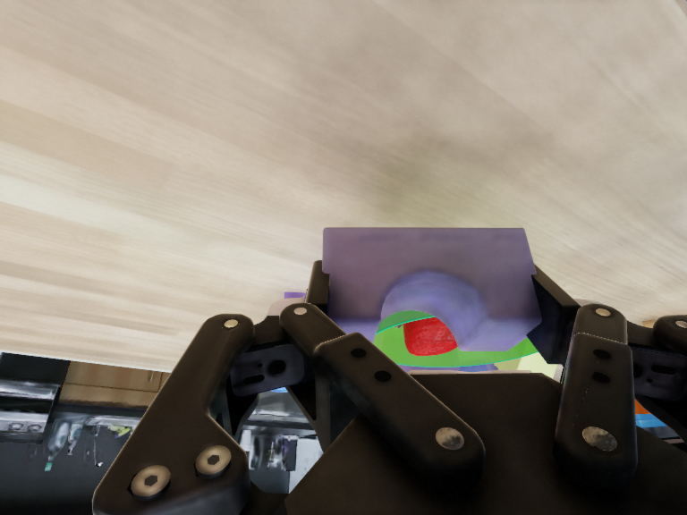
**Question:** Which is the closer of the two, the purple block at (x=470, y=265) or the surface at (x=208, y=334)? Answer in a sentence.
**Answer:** Between the purple block at (x=470, y=265) and the surface at (x=208, y=334), the lens is nearest to the surface at (x=208, y=334).

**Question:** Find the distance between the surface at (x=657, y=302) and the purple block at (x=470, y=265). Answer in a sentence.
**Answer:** distance from the surface at (x=657, y=302) to the purple block at (x=470, y=265) is roughly 28.0 cm

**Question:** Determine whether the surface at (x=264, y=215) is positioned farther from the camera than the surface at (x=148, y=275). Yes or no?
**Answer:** No.

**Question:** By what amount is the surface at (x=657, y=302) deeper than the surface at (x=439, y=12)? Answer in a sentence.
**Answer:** In this image, the surface at (x=657, y=302) is behind the surface at (x=439, y=12) by roughly 20.6 cm.

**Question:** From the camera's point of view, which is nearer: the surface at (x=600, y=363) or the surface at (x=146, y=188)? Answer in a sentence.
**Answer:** Of the surface at (x=600, y=363) and the surface at (x=146, y=188), nearest the camera position is the surface at (x=600, y=363).

